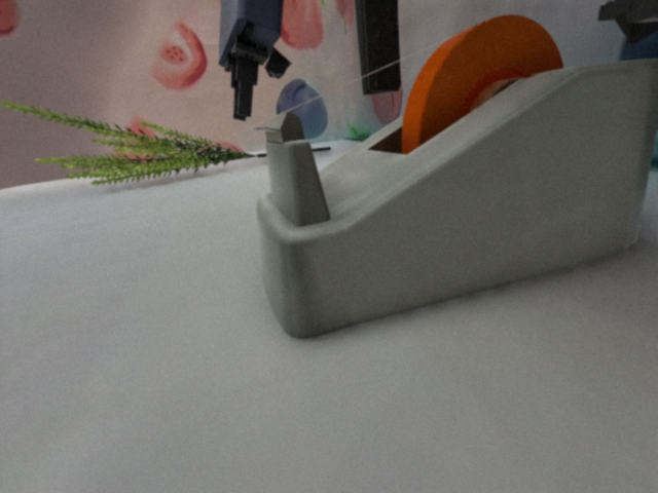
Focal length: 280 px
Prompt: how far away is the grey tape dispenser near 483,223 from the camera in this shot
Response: Roughly 2.7 inches.

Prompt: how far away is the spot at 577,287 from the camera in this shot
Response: Roughly 2.8 inches.

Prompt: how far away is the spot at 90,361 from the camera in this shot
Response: Roughly 2.7 inches.

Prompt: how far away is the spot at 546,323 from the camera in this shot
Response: Roughly 2.4 inches.

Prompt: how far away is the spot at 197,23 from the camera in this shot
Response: Roughly 19.5 inches.

